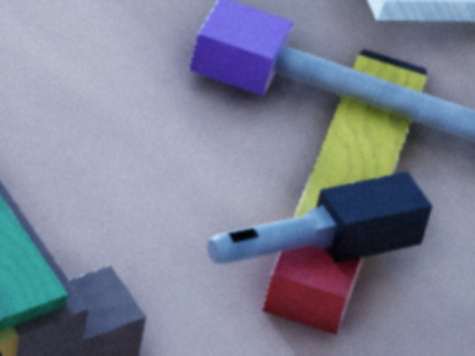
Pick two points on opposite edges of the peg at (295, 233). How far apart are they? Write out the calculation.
Actual span ≈ 7.9 cm
Opposite edges: (207, 253), (430, 203)
Apparent span = √((430 - 207)² + (253 - 203)²) = 229 px
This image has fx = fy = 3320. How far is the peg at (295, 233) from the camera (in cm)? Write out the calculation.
Depth = focal length × actual span / apparent span = 3320 × 7.9 / 229 = 114.5 cm
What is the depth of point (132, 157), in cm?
114.5
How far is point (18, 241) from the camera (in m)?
1.047
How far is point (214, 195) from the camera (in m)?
1.138
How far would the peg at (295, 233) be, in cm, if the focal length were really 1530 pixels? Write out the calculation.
Depth = focal length × actual span / apparent span = 1530 × 7.9 / 229 = 52.8 cm
